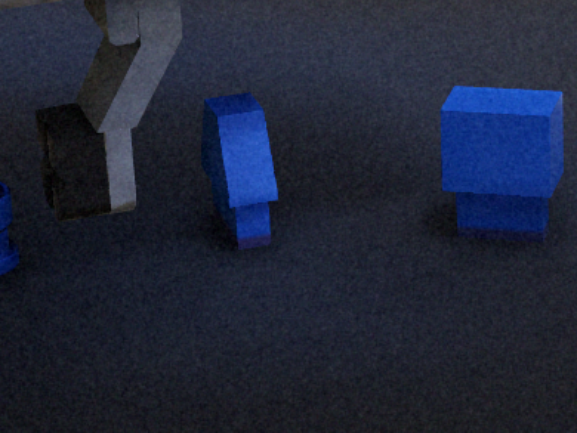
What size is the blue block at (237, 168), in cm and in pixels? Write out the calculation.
Physical span ≈ 2.9 cm
Edges: (225, 96), (251, 247)
Apparent span = √((251 - 225)² + (247 - 96)²) = 153 px
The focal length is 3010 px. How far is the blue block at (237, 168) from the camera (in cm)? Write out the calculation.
Distance = focal length · physical span / apparent span = 3010 · 2.9 / 153 = 57.1 cm
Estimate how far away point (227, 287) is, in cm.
55.7
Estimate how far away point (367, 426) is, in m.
0.50
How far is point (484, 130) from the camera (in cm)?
56.2
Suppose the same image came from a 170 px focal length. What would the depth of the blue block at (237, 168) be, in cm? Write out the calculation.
Distance = focal length · physical span / apparent span = 170 · 2.9 / 153 = 3.2 cm
